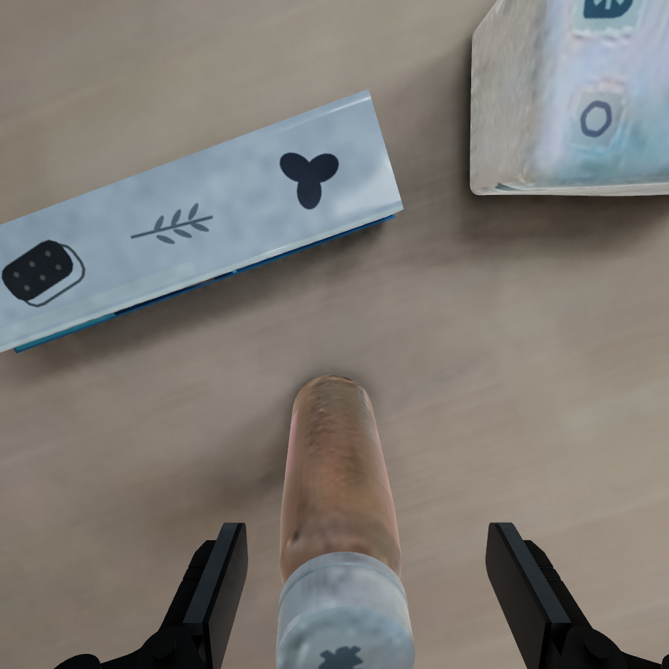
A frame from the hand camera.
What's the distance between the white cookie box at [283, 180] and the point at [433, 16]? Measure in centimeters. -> 15.3 centimeters
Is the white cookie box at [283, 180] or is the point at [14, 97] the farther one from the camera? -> the point at [14, 97]
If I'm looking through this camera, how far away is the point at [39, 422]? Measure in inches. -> 10.3 inches
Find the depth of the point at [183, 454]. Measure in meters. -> 0.268 meters
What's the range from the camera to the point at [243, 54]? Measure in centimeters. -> 20.8 centimeters
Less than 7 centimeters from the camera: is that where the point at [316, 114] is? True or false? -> false
